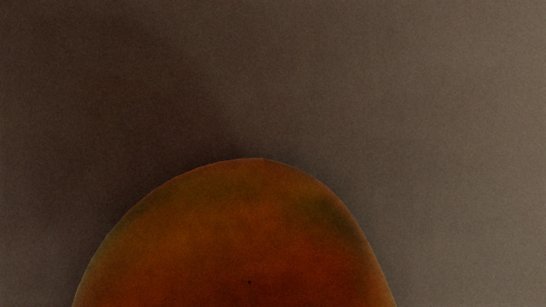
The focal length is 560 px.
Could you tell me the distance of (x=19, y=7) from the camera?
0.09 m

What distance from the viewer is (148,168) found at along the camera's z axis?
0.334 ft

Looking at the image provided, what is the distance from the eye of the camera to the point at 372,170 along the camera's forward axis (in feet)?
0.34

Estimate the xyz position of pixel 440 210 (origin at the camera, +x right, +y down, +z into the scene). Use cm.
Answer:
(3.2, 1.1, 10.7)

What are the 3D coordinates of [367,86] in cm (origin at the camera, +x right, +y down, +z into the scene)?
(1.7, -1.2, 9.9)

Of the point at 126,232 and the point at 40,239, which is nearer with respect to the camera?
the point at 126,232

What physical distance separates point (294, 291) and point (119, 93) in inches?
2.24

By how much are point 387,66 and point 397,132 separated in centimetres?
1.2

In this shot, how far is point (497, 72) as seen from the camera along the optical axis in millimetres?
99

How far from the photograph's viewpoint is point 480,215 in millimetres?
107

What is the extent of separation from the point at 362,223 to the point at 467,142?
2.5cm

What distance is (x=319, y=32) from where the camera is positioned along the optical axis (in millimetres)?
95

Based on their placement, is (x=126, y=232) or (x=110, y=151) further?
(x=110, y=151)

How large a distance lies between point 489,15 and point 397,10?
16 mm

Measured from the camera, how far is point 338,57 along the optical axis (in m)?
0.10

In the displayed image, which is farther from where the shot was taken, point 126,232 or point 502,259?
point 502,259

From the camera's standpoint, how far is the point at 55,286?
0.11 m

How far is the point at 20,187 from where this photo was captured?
0.335ft

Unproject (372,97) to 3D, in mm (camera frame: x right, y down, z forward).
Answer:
(18, -10, 99)

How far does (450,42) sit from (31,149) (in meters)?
0.08
